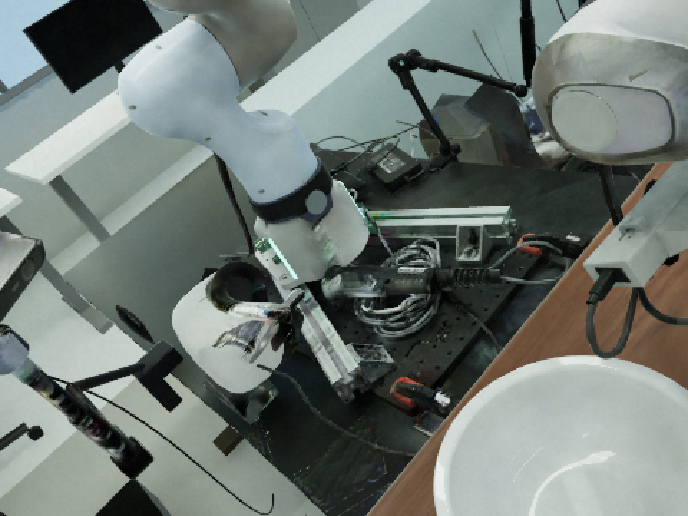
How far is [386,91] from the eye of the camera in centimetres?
217.8

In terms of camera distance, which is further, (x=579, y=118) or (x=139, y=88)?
(x=139, y=88)

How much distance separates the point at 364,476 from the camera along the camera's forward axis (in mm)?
664

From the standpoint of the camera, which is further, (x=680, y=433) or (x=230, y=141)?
(x=230, y=141)

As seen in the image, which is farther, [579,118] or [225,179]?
[225,179]

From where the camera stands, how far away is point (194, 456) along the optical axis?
6.247ft

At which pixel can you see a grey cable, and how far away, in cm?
(377,320), 80.7 cm

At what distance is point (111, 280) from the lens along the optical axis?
138.7 cm

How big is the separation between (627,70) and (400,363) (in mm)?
499

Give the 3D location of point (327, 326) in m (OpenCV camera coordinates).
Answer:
(-0.022, 0.091, 0.809)

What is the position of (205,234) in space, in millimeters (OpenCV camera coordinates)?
(-309, -53, 1342)

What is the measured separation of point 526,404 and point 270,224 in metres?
0.470

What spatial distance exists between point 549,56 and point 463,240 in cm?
51.2

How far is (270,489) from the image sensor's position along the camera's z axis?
1.668 meters

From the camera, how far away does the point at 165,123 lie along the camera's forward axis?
0.719 meters

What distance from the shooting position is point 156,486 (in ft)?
6.154

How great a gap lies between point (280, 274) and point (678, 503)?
0.618 metres

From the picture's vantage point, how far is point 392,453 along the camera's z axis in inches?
25.63
